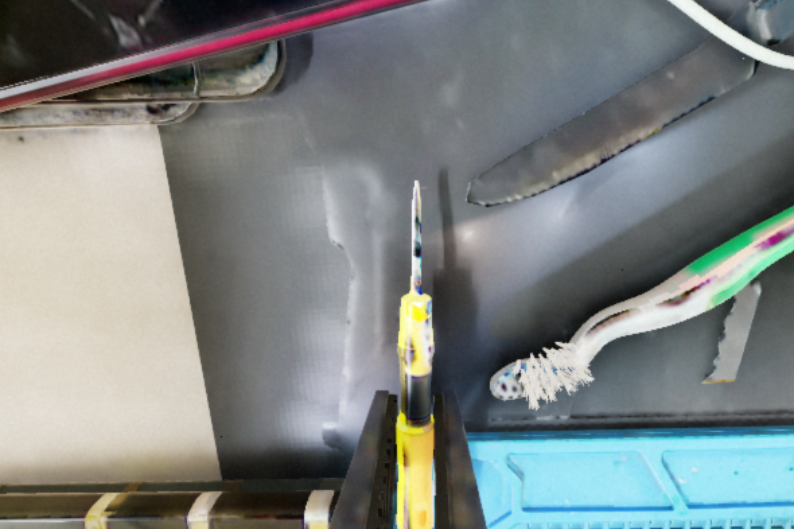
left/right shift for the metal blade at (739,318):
right 11.5 cm
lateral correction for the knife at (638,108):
right
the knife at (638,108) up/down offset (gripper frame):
up 10.3 cm
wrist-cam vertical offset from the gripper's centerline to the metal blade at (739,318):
up 3.2 cm
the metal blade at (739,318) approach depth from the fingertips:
1.3 cm
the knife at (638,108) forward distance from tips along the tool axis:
1.0 cm
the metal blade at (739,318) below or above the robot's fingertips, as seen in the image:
above
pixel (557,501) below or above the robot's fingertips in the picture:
below
